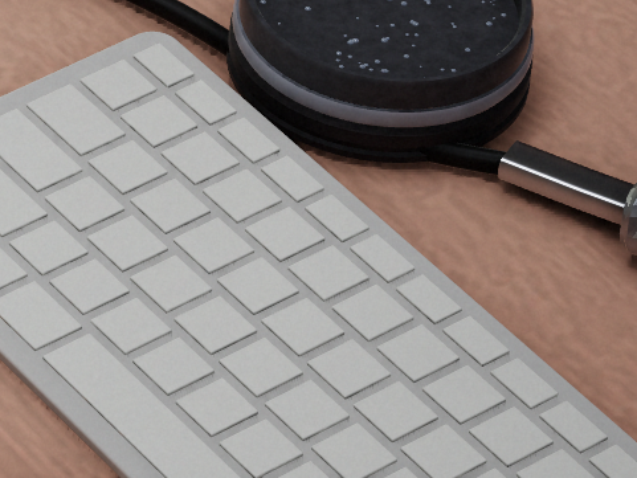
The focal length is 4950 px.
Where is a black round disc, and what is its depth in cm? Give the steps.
Position in the image: (380, 15)
Endpoints: (230, 19), (533, 49)
Apparent size = √((533 − 230)² + (49 − 19)²) = 304 px
Physical size ≈ 8.3 cm
Depth = focal length × physical size / apparent size = 4950 × 8.3 / 304 = 135.1 cm
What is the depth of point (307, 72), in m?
1.335
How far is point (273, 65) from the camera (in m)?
1.344
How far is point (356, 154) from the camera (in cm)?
134.0
